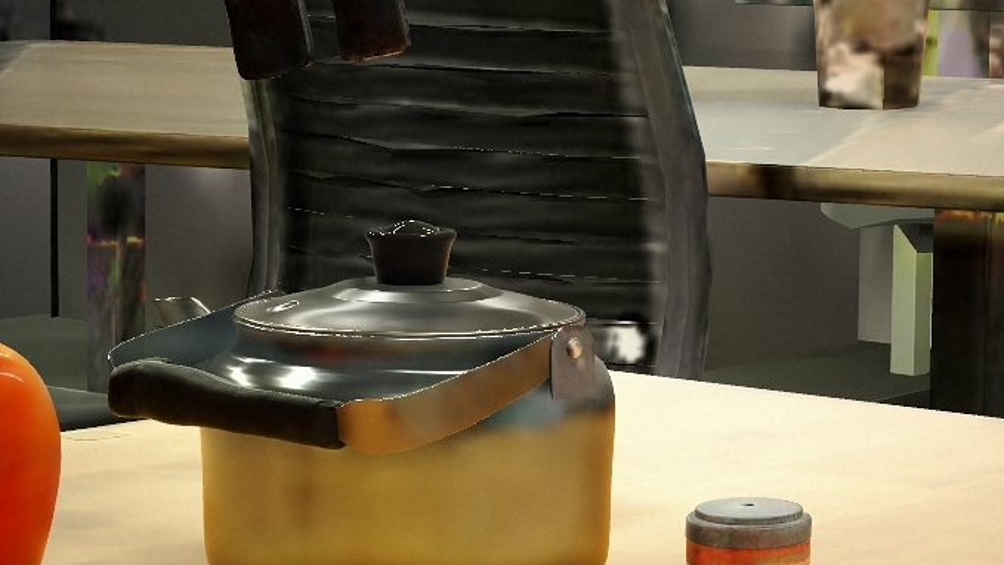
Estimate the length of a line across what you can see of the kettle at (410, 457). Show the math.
True size ≈ 11.1 cm
Edges: (201, 443), (612, 471)
Apparent size = √((612 − 201)² + (471 − 443)²) = 412 px
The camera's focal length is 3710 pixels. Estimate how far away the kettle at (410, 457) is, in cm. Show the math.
Depth = focal length × true size ÷ apparent size = 3710 × 11.1 ÷ 412 = 100.0 cm
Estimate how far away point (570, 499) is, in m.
0.99
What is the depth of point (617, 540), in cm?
109.5
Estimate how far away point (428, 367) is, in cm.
97.2
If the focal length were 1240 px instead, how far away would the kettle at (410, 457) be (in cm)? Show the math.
Depth = focal length × true size ÷ apparent size = 1240 × 11.1 ÷ 412 = 33.4 cm
